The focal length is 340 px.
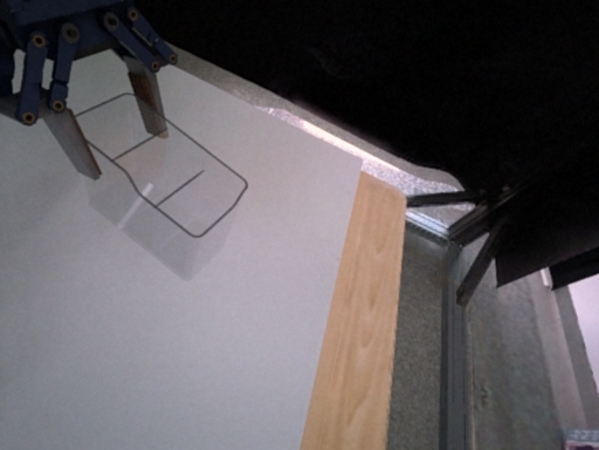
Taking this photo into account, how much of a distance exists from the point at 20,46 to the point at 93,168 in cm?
8.4

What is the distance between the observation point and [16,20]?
176 millimetres

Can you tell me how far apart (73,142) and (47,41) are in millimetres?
63

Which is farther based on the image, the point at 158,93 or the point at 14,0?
the point at 158,93

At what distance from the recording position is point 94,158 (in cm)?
25.1

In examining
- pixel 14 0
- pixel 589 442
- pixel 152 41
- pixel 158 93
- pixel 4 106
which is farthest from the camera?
pixel 589 442

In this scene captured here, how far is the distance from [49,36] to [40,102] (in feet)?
0.125

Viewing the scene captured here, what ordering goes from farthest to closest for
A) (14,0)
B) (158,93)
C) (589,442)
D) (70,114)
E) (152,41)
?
(589,442), (158,93), (152,41), (70,114), (14,0)

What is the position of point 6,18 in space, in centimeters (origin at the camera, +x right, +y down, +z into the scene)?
(-15.4, -10.8, 17.8)

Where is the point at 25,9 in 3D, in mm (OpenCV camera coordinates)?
(-143, -112, 176)

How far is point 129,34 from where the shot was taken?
9.17 inches

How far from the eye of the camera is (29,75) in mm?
193

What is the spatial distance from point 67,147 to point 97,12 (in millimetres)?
91

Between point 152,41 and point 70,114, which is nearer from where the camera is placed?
point 70,114

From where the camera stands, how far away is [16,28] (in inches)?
7.23

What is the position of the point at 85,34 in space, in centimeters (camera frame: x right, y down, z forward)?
(-13.4, -12.0, 21.4)

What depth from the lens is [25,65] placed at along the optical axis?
0.625ft

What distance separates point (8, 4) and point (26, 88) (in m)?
0.042

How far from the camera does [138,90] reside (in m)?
0.275

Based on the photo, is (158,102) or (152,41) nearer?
(152,41)

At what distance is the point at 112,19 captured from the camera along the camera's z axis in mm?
216

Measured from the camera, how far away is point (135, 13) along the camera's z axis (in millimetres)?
231

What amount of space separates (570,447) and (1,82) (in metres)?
1.690
